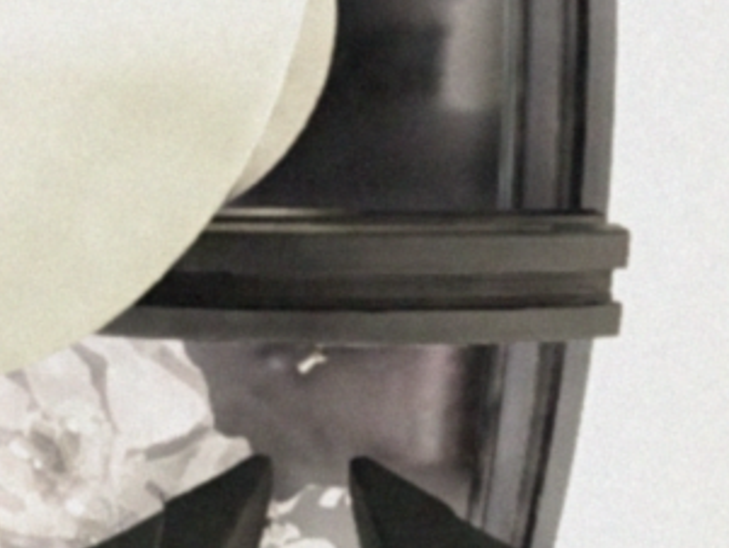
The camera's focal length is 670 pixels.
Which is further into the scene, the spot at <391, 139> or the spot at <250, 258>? The spot at <391, 139>
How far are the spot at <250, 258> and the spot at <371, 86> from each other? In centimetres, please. 5.5 cm
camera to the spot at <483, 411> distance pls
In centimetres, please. 15.8 cm
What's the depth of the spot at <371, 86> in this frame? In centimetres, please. 14.2 cm
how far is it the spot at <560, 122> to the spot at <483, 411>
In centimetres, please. 7.0 cm
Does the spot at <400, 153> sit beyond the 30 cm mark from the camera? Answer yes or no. No
